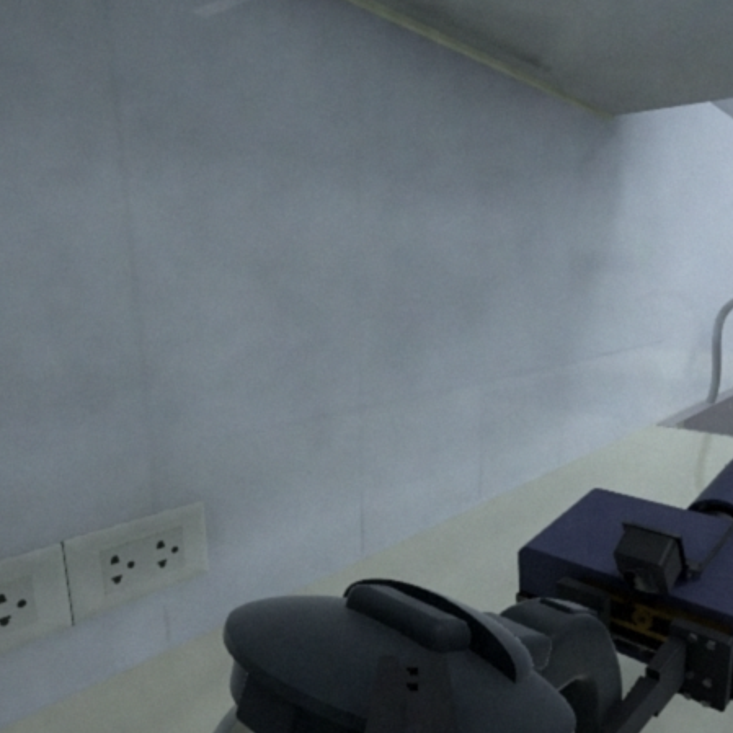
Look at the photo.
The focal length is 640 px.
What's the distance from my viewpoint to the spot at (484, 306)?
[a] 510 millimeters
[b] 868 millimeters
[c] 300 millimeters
[b] 868 millimeters
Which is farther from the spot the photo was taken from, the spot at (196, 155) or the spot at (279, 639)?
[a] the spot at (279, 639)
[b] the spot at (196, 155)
[b] the spot at (196, 155)
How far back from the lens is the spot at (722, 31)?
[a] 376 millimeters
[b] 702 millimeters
[b] 702 millimeters
